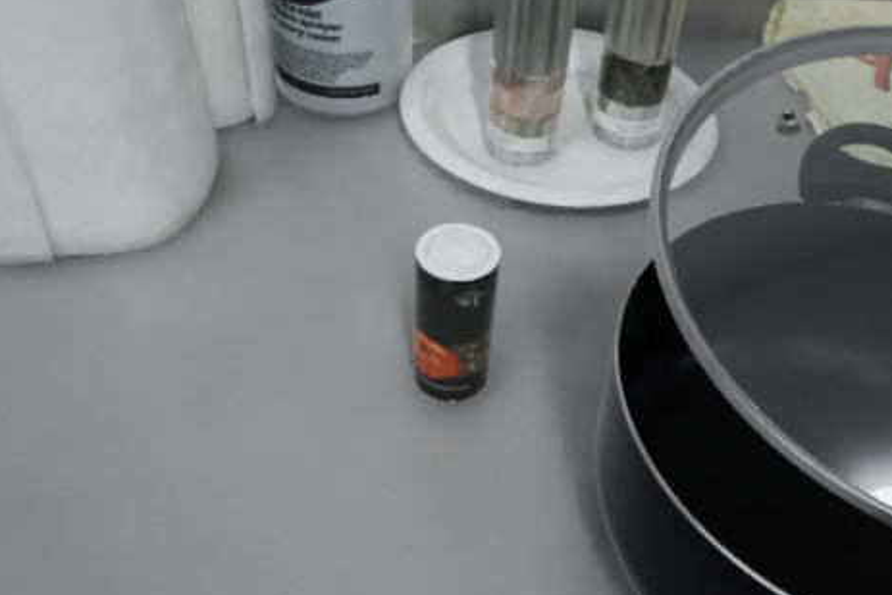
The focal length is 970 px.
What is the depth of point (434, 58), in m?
0.725
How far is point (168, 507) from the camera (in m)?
0.444
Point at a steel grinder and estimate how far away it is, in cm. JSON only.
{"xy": [638, 97], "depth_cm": 67.0}
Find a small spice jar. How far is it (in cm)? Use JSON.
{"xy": [459, 324], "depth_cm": 46.9}
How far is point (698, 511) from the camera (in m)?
0.475
